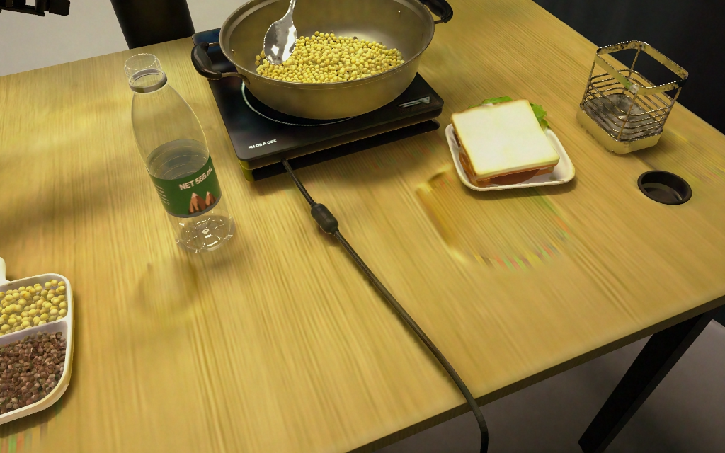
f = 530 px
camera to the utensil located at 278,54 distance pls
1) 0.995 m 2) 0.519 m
2)
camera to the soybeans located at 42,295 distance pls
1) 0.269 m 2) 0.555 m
2)
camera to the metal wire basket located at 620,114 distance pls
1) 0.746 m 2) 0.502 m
1)
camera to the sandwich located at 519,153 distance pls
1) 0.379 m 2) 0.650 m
2)
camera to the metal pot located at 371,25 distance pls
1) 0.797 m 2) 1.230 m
1)
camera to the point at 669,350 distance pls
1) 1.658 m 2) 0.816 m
2)
